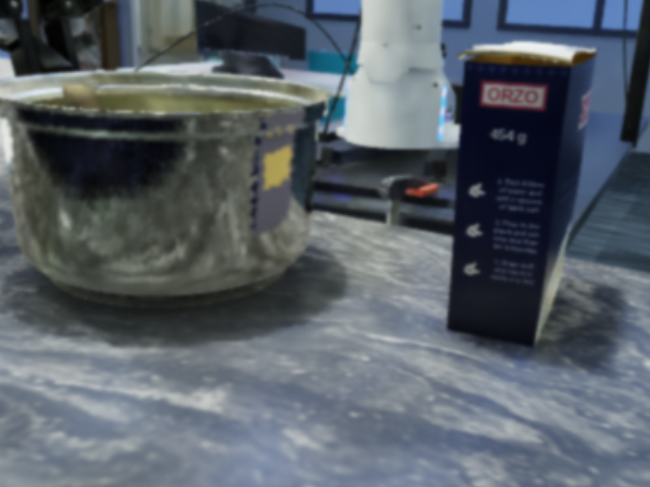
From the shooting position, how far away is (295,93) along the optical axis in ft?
1.477

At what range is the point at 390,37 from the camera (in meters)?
0.982

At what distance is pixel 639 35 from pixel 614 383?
1259 millimetres

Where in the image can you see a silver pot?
(103, 149)

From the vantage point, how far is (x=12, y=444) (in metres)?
0.254

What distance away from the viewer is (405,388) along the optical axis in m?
0.299

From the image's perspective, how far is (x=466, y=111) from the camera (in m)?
0.321

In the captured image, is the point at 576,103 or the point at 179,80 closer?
the point at 576,103

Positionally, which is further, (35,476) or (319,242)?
(319,242)

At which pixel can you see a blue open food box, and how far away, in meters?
[531,166], 0.317 meters

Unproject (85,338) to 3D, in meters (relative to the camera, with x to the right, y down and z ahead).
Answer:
(-0.106, 0.042, 0.333)

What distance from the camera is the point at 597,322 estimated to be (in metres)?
0.369

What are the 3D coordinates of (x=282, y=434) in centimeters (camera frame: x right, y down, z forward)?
(-1.5, 6.8, 26.4)

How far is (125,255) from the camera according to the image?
34.3 centimetres

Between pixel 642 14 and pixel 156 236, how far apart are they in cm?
130.3

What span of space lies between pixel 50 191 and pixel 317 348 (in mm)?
141

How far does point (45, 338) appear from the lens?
1.088ft

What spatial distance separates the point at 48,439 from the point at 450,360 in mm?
165

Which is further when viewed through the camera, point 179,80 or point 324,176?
point 324,176
